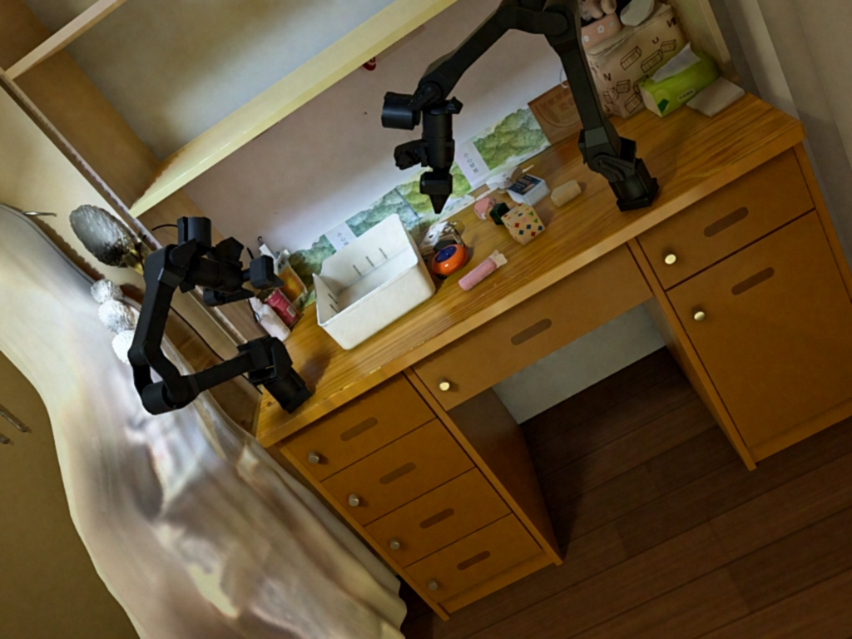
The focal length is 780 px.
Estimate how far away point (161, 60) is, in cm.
177.6
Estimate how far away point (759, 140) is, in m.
1.409
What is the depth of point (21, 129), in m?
1.499
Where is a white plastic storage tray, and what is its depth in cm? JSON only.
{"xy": [349, 282], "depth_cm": 193.5}
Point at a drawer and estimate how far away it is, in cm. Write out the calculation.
Pixel: (418, 461)
Opposite edges: (342, 505), (456, 439)
Apparent size = sqrt((456 - 342)^2 + (505 - 439)^2) = 132 px
Actual size: about 30.3 cm
Depth = focal length * actual size / apparent size = 780 * 30.3 / 132 = 179.0 cm
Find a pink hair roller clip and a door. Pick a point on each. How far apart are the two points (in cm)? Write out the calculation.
Pink hair roller clip: at (481, 271), depth: about 157.5 cm
Door: at (765, 364), depth: about 165.2 cm
Offset across the image: about 63.5 cm
Depth offset = 165.2 - 157.5 = 7.7 cm
Total distance = sqrt(offset across the image^2 + depth offset^2) = sqrt(63.5^2 + 7.7^2) = 64.0 cm
